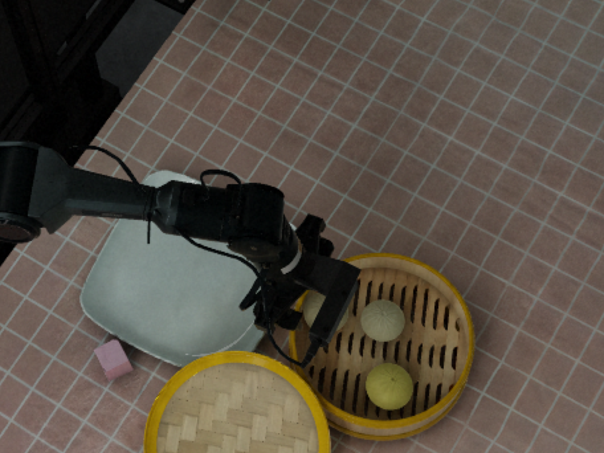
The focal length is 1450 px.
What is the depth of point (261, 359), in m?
1.721
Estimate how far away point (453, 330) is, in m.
1.766
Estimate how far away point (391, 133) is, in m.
1.913
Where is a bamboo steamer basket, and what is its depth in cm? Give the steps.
Location: (433, 285)
Opposite edges: (346, 434), (432, 267)
Apparent span = √((432 − 346)² + (434 − 267)²) = 188 px
True span ≈ 22.9 cm
Depth = focal length × true span / apparent span = 1450 × 22.9 / 188 = 176.6 cm
